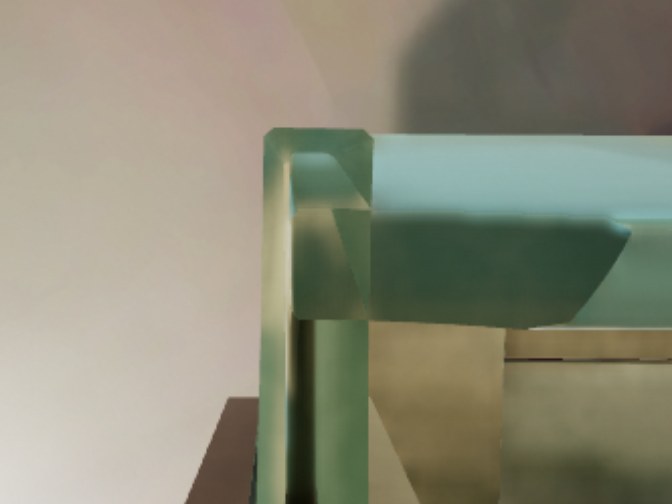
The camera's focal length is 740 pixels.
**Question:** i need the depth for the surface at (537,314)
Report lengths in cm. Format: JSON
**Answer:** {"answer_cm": 1.9}

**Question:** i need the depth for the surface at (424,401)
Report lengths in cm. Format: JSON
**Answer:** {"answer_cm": 16.5}

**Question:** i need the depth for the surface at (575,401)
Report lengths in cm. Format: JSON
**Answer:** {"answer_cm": 17.1}

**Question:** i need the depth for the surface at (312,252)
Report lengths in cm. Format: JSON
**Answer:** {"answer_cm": 2.6}

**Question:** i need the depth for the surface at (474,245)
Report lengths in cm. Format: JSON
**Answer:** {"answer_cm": 2.7}

